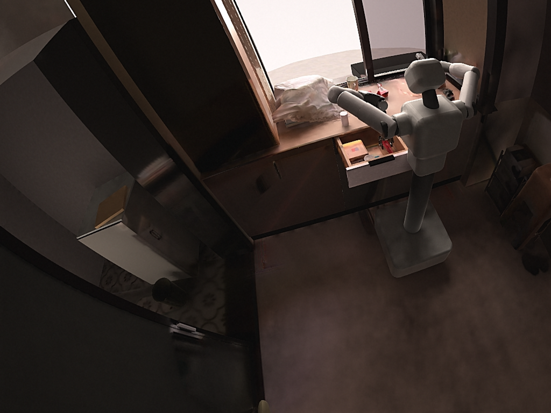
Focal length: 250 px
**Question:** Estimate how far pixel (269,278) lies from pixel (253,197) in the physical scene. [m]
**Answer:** 0.72 m

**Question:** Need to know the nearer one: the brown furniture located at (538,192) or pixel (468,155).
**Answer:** the brown furniture located at (538,192)

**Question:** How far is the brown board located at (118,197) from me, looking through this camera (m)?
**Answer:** 1.66 m

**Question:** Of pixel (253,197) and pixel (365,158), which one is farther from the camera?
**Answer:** pixel (253,197)

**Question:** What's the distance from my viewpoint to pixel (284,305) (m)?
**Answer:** 1.88 m

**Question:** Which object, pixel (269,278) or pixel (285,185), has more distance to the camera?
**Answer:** pixel (269,278)

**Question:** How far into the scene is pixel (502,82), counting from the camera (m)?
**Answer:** 1.03 m

